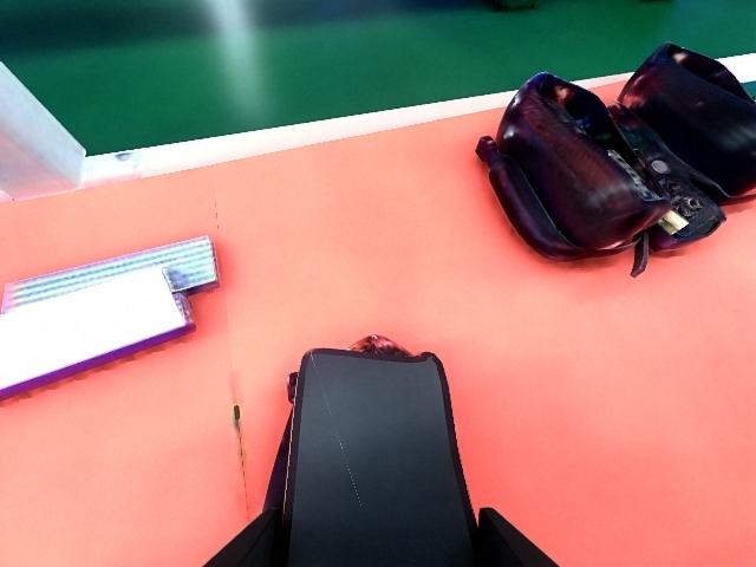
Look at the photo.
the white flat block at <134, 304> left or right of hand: left
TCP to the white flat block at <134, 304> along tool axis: 7.7cm
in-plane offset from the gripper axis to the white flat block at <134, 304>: left 11.0cm; up 3.7cm
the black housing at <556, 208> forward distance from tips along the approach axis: 10.7cm
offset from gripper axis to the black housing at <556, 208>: right 9.3cm; up 8.1cm
